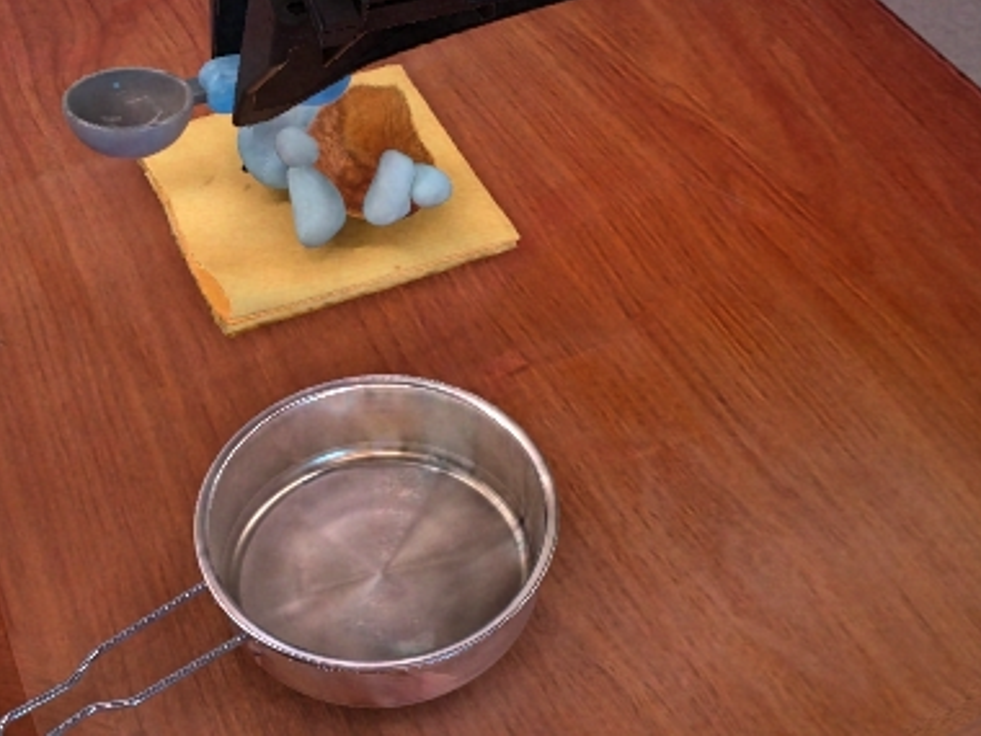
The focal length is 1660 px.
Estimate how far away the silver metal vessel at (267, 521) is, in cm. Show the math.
Physical span ≈ 7.6 cm
Edges: (259, 413), (281, 681)
Span in pixels = √((281 - 259)² + (681 - 413)²) = 269 px
Distance from the camera = focal length × physical span / span in pixels = 1660 × 7.6 / 269 = 46.9 cm
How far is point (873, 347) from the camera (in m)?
0.525
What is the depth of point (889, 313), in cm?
53.5
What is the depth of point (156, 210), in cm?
57.8
